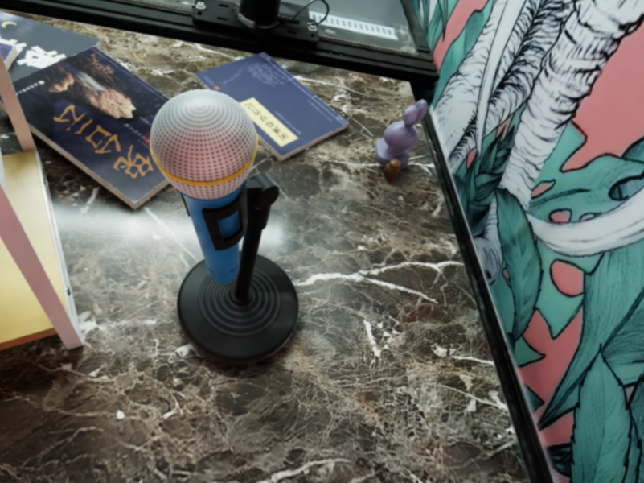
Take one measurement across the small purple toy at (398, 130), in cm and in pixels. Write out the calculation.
Real size ≈ 4.2 cm
Edge pixels: (388, 126), (417, 139)
Size in the image = √((417 − 388)² + (139 − 126)²) = 32 px
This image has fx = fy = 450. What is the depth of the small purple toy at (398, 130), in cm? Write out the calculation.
Distance = focal length × real size / size in the image = 450 × 4.2 / 32 = 59.1 cm
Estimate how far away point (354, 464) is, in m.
0.370
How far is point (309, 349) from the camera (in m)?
0.423
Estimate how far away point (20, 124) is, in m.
0.418
